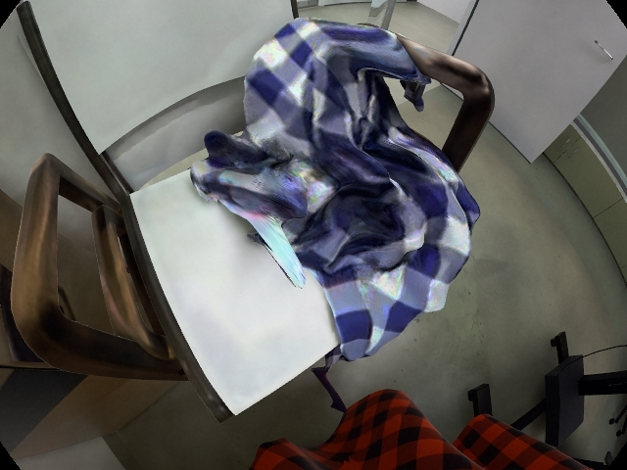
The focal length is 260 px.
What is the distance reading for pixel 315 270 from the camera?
1.116 ft

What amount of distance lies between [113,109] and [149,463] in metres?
1.140

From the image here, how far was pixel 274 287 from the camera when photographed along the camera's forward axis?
0.330 metres

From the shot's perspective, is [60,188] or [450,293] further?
[450,293]

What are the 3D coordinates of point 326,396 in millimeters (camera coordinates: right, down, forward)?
(45, 545, 758)

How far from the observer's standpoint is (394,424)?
0.366 metres

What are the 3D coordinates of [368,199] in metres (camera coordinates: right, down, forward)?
(0.069, -0.045, 0.316)

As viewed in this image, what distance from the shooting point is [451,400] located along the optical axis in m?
0.762

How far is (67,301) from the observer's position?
0.916 feet

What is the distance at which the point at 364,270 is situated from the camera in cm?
32.9

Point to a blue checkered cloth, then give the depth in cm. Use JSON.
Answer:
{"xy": [310, 188], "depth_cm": 30.8}

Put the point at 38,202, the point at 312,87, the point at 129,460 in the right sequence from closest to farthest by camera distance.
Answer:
1. the point at 38,202
2. the point at 312,87
3. the point at 129,460

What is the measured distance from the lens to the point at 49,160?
0.183 meters

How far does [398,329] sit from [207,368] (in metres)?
0.246

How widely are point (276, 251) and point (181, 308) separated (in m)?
0.161

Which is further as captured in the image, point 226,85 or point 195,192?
point 226,85

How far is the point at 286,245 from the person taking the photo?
0.850 feet

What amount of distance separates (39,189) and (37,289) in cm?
12.3
